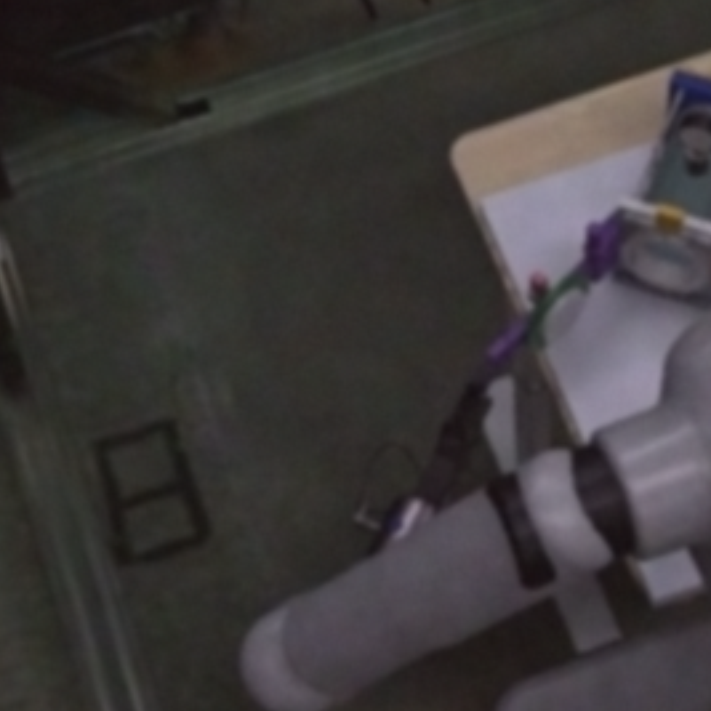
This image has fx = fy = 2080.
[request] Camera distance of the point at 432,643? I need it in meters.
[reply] 1.51
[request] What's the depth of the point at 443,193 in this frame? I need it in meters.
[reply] 3.01
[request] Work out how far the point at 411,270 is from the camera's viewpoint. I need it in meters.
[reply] 2.95
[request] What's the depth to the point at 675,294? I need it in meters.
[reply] 2.15
